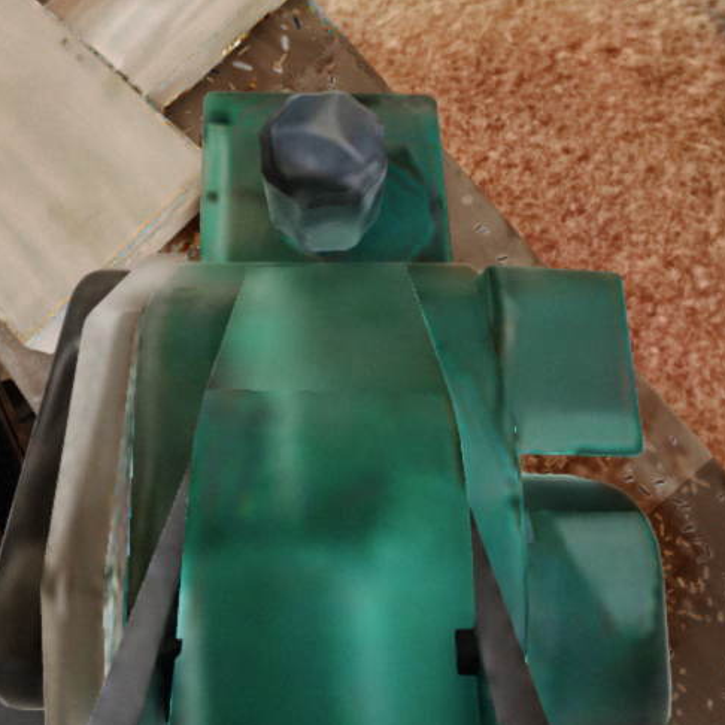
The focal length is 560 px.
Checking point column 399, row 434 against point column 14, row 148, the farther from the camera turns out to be point column 14, row 148.
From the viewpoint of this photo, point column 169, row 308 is 6.0 in away.
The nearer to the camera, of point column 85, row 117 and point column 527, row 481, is point column 527, row 481.
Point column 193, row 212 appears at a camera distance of 12.8 in.
